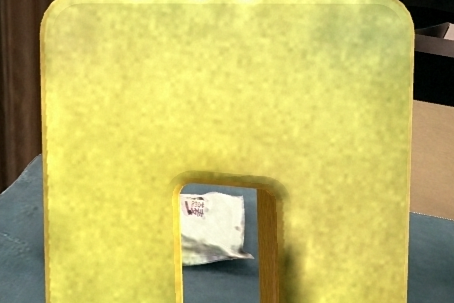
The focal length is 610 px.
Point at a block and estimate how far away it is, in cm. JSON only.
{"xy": [300, 135], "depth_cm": 11.5}
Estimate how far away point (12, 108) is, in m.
0.839
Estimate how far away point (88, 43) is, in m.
0.113
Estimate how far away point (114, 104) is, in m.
0.114
